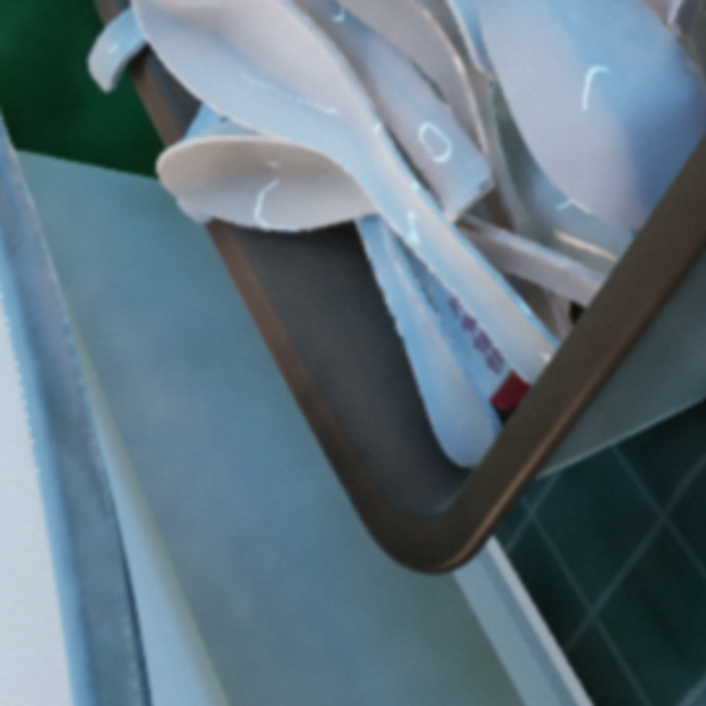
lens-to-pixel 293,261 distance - 0.40 m
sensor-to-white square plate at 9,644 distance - 0.20 m
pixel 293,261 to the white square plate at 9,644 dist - 0.21 m
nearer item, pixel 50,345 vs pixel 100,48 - Pixel 50,345
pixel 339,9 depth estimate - 0.36 m
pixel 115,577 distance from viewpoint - 0.14 m
